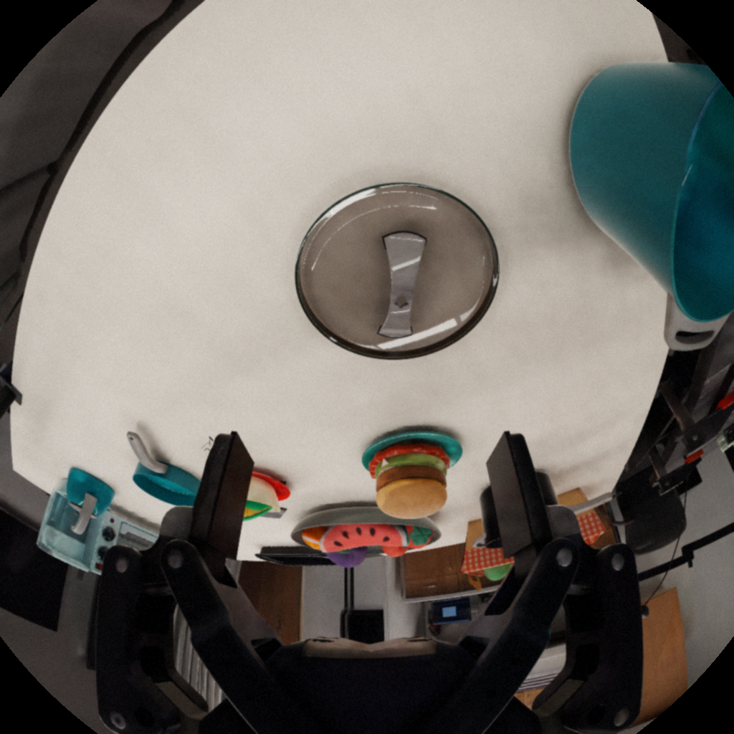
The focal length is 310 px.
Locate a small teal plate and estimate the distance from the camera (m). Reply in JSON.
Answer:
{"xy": [449, 442], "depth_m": 0.280}

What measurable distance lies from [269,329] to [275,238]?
2.48 inches

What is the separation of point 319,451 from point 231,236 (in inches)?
8.76

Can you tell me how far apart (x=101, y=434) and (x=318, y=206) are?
1.345 feet

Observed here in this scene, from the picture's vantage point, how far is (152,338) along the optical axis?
0.194 meters

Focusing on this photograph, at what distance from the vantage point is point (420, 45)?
80 mm

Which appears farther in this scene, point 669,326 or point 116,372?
point 116,372

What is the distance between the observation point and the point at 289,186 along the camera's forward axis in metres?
0.129

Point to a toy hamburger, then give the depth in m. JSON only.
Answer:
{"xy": [421, 479], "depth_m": 0.251}

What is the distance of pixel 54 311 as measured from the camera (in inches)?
6.55

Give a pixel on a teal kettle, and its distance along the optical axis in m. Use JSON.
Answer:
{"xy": [97, 492], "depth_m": 0.431}

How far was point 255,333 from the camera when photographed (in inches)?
7.66

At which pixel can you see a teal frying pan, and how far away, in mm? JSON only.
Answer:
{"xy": [183, 489], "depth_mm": 405}

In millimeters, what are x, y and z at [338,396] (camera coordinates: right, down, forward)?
(-22, 23, 241)

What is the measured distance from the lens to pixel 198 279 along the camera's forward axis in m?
0.163

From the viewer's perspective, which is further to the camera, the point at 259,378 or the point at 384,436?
the point at 384,436

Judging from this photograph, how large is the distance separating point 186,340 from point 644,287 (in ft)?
1.094

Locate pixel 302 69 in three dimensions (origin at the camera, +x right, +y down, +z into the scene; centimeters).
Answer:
(-2.7, -12.5, 8.8)

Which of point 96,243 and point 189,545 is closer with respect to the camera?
point 189,545

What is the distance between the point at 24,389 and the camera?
24.4cm

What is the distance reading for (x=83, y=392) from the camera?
0.797ft
